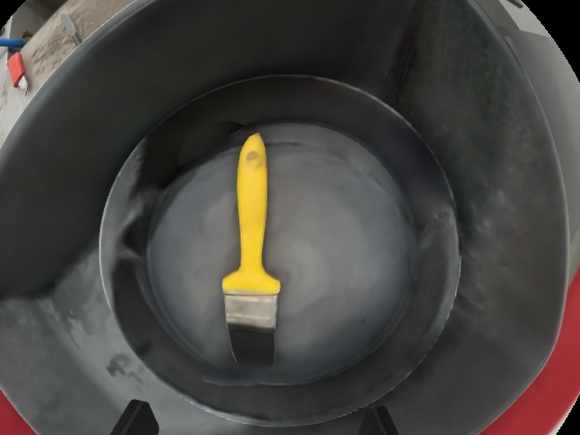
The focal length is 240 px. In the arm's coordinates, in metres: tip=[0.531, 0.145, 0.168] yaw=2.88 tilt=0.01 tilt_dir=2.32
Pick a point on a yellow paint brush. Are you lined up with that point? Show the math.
Yellow paint brush: pixel (240, 288)
Going straight down, the gripper lands at: (263, 302)
Offset right in the picture ≈ -0.019 m
Offset up in the picture ≈ 0.012 m
Picture right, in the arm's axes = (cos(yaw), sin(yaw)) = (cos(2.88), sin(2.88)) = (-0.966, 0.259)
Picture up, in the arm's axes = (-sin(yaw), cos(yaw)) = (-0.259, -0.966)
Move = offset right × picture right + offset up × picture up = -0.019 × (-0.966, 0.259) + 0.012 × (-0.259, -0.966) = (0.015, -0.017) m
Target = tip + move = (0.531, 0.145) + (0.015, -0.017) = (0.546, 0.128) m
Length of the move = √(0.015² + (-0.017)²) = 0.023 m
Lined up (within 0.02 m)? 0.023 ≥ 0.02, so no
